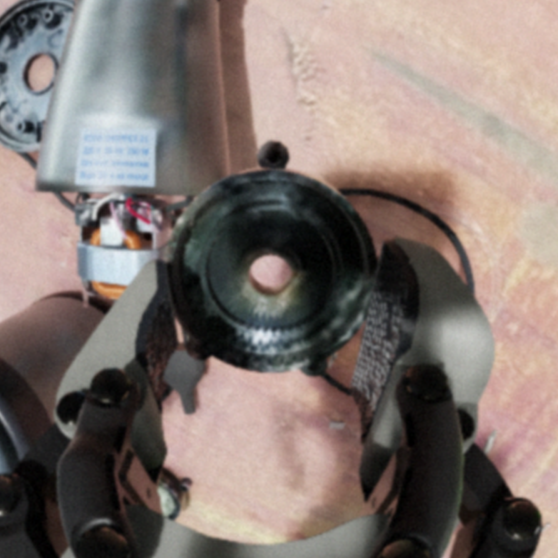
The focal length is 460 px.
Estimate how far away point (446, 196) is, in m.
0.256
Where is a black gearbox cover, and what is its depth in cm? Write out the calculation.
Location: (246, 204)
Edges: (187, 207), (345, 344)
Size in the image = √((345 − 187)² + (344 − 207)²) = 209 px
Actual size ≈ 5.8 cm
Distance = focal length × actual size / size in the image = 460 × 5.8 / 209 = 12.8 cm
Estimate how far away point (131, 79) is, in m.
0.174
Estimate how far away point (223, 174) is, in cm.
20.6
